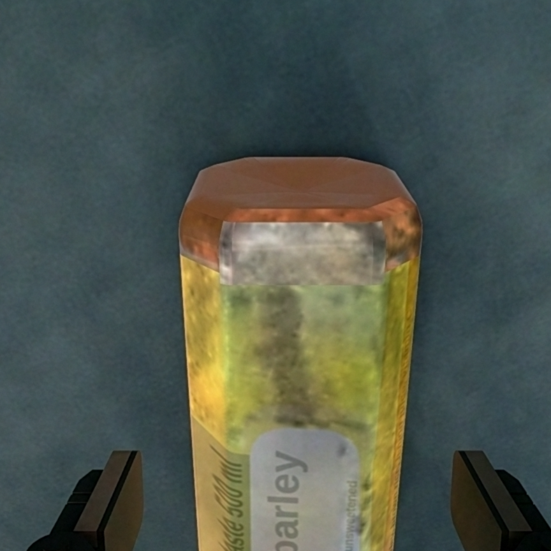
Checking: how far is the drink bottle at 277,337 from my camera right now?
Options: 23in | 10in | 15in | 6in
6in
Which sits in front relative to the camera, the spot at 373,363 or the spot at 496,430?
Options: the spot at 373,363 | the spot at 496,430
the spot at 373,363
Distance of the spot at 398,50 from the lens?
Options: 4in | 2in | 7in | 14in
7in
What's the range from the camera to the spot at 465,472?
Options: 1in | 6in | 3in | 2in
6in
Please tell me whether the spot at 530,53 or the spot at 175,410 is farther from the camera.
Options: the spot at 530,53 | the spot at 175,410
the spot at 175,410
How far do you reckon the drink bottle at 277,337 is from the spot at 231,71?
Options: 3in | 2in
3in
